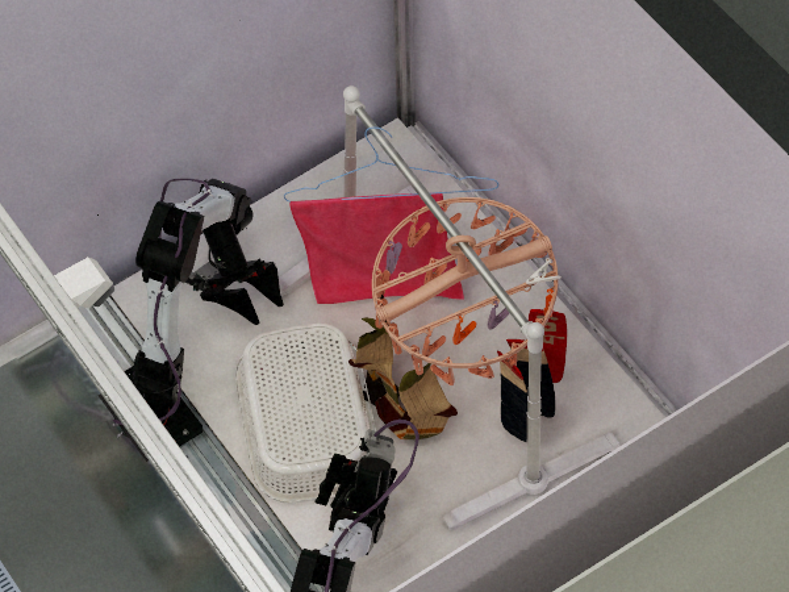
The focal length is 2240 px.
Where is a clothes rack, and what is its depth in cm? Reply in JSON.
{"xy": [533, 484], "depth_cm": 413.5}
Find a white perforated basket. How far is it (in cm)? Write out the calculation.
Position in the image: (253, 432)
Edges: (243, 425), (369, 400)
Size in pixels = sqrt((369 - 243)^2 + (425 - 400)^2) = 128 px
True size: about 24.5 cm
Depth = focal length * true size / size in pixels = 2240 * 24.5 / 128 = 428.8 cm
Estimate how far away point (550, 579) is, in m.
3.393
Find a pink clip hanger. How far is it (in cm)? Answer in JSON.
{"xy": [433, 286], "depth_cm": 395.4}
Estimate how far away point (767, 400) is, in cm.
332.7
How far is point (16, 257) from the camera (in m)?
3.348
